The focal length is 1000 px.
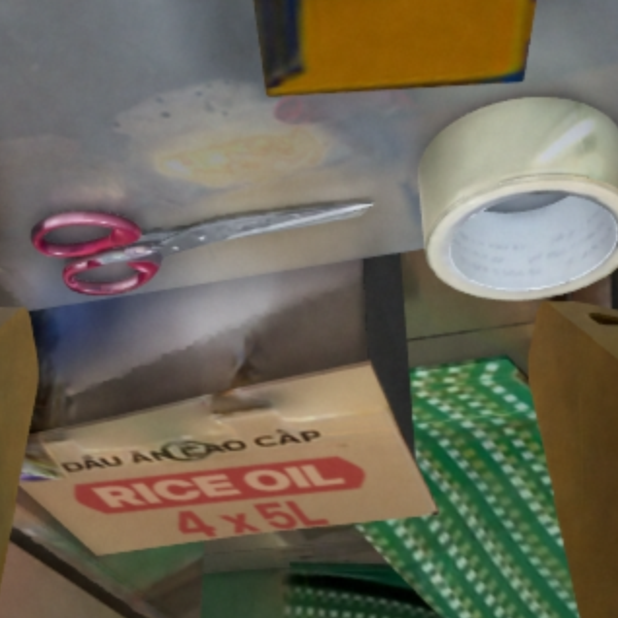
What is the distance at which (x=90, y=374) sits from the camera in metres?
0.588

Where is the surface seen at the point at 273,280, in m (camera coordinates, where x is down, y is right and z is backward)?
(-0.017, -0.021, -0.585)

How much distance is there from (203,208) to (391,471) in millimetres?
191

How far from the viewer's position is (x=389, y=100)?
451 millimetres

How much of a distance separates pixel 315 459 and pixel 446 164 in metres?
0.203

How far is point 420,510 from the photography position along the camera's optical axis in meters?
0.630

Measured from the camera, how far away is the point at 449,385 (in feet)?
3.581

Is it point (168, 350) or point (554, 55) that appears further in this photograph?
point (168, 350)

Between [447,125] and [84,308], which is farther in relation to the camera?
[84,308]

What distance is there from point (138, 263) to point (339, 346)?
11.8 cm

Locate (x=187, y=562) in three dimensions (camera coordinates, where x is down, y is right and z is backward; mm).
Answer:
(222, -107, -882)

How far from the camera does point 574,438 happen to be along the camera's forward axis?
0.456 feet

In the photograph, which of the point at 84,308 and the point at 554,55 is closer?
the point at 554,55

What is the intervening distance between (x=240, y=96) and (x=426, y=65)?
242 mm

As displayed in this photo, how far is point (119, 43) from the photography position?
419 mm

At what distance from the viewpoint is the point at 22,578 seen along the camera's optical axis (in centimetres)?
62.9

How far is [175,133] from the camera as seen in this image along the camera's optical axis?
1.533 feet
